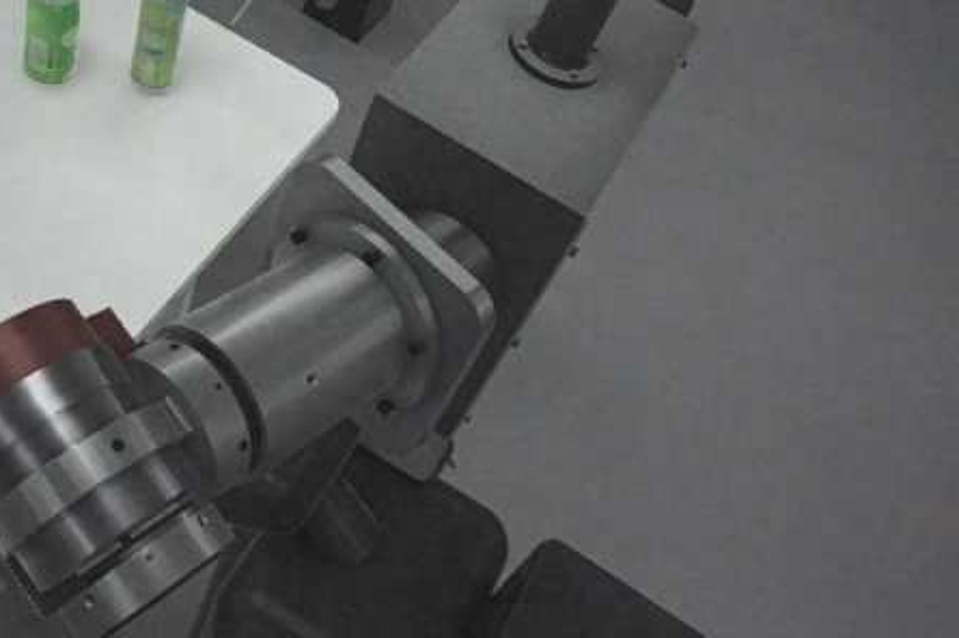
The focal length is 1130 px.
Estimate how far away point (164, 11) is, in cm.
133.1
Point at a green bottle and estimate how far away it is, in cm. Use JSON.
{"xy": [59, 33], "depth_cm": 132.1}
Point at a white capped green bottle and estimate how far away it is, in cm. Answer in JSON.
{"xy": [156, 50], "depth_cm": 137.5}
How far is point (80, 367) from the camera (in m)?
0.568
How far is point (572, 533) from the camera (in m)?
2.164
